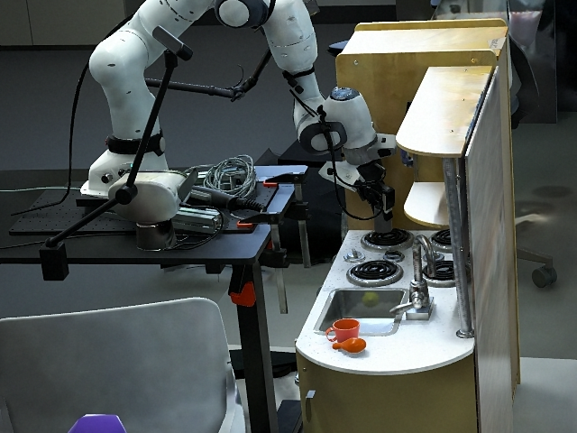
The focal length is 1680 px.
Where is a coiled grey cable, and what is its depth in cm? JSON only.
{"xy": [222, 166], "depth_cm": 411.8}
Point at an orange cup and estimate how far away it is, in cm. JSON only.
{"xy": [351, 328], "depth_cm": 363.5}
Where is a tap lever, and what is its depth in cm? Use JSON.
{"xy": [405, 307], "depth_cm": 367.7}
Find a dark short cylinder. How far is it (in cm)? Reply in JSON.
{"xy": [150, 235], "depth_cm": 381.2}
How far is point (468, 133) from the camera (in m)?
3.53
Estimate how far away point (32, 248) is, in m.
3.91
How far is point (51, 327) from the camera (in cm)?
303.4
